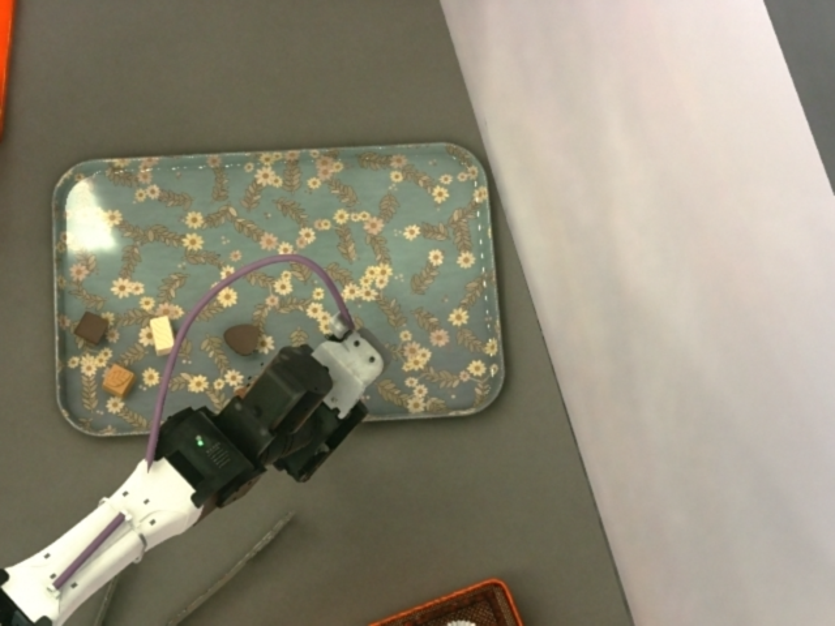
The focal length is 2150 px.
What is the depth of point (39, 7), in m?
2.273
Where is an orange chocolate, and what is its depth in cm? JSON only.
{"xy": [119, 374], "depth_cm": 213.0}
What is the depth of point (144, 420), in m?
2.135
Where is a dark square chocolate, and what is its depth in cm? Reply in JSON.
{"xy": [94, 330], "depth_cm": 214.3}
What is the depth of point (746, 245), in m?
1.427
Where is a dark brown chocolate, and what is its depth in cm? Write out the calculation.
Location: (245, 334)
Endpoints: (224, 339), (258, 339)
Size in the image = 258 - 224 = 34 px
Real size: about 3.4 cm
Depth = focal length * real size / size in the image = 2150 * 3.4 / 34 = 215.0 cm
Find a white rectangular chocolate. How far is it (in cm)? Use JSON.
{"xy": [162, 342], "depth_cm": 214.3}
